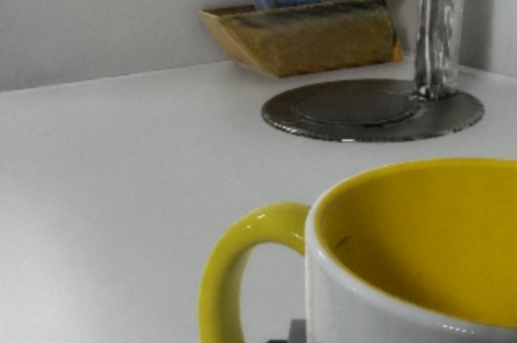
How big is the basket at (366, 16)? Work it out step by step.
Physical size: about 21.8 cm
Edge pixels: (220, 45), (394, 28)
Size in pixels = sqrt((394 - 220)^2 + (45 - 28)^2) = 175 px
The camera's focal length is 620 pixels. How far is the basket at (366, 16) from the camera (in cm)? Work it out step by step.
Depth = focal length * physical size / size in pixels = 620 * 21.8 / 175 = 77.2 cm
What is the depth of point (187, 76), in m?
0.761
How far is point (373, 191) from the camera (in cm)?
15.3
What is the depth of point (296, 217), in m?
0.146
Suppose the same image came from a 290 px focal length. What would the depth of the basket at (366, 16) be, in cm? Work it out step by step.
Depth = focal length * physical size / size in pixels = 290 * 21.8 / 175 = 36.1 cm
